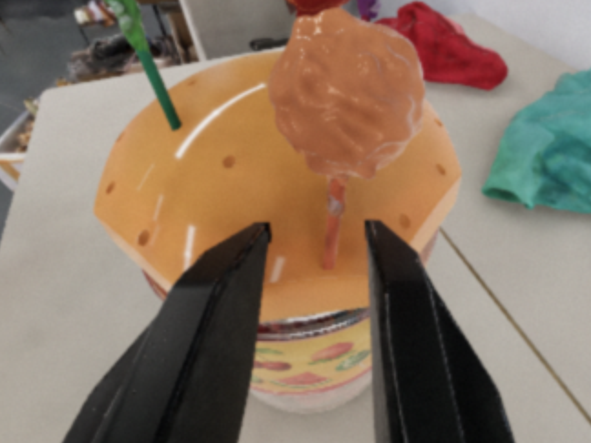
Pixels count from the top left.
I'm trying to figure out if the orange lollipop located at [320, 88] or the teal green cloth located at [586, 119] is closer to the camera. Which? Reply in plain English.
Should be the orange lollipop.
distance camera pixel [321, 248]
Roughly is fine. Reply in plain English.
Its depth is about 11 cm.
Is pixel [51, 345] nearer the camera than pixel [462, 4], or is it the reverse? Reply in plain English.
I'd say pixel [51, 345].
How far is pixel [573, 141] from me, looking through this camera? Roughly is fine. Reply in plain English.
Roughly 31 cm from the viewpoint.
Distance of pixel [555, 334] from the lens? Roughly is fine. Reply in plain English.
27 cm.
